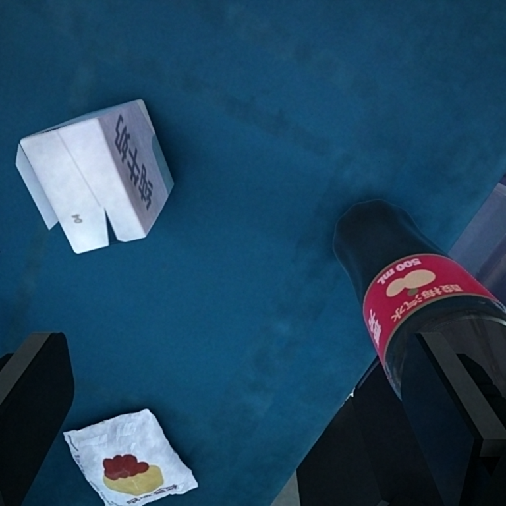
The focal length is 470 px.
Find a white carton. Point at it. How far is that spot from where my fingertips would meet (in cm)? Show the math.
Where the fingertips would meet: pixel (237, 348), depth: about 12.7 cm
White carton: pixel (98, 205), depth: about 23.9 cm
Forward = object depth - fingertip depth = 23.9 - 12.7 = 11.2 cm
Right of the fingertips: about -7.4 cm
Down from the fingertips: about -4.9 cm
Straight-line distance = sqrt(forward^2 + right^2 + down^2) = sqrt(11.2^2 + (-7.4)^2 + (-4.9)^2) = 14.3 cm
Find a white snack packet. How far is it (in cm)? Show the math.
Location: (103, 452)
Opposite edges: (83, 474), (171, 448)
Span in the image = sqrt((171 - 83)^2 + (474 - 448)^2) = 92 px
Real span: about 8.1 cm
Depth = focal length * real span / span in the image = 470 * 8.1 / 92 = 41.4 cm
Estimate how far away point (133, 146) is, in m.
0.268
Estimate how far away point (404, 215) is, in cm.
32.1
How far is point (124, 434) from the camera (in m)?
0.413
